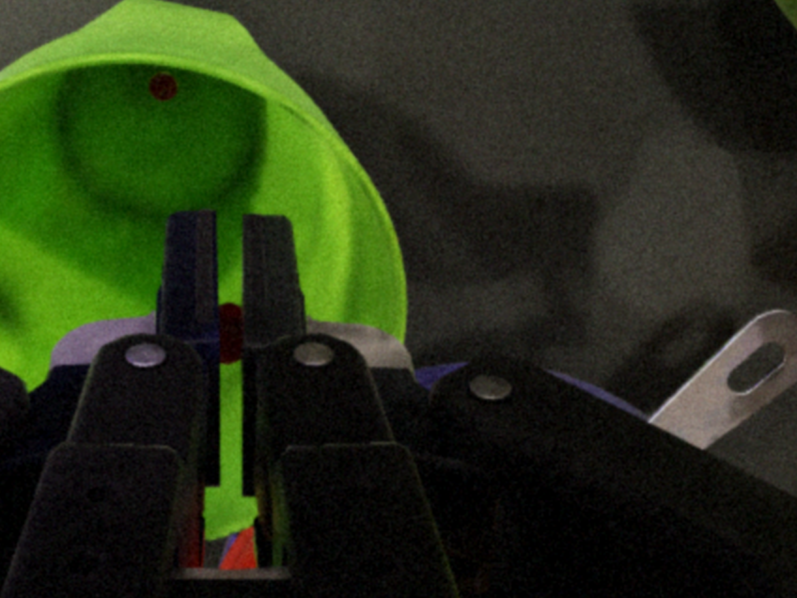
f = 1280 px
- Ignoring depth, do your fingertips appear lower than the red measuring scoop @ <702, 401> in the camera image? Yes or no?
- no
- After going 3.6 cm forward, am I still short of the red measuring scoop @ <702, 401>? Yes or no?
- yes
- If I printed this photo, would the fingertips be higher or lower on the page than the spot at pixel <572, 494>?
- higher
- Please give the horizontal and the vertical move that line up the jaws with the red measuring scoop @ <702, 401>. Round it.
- right 10 cm, down 7 cm
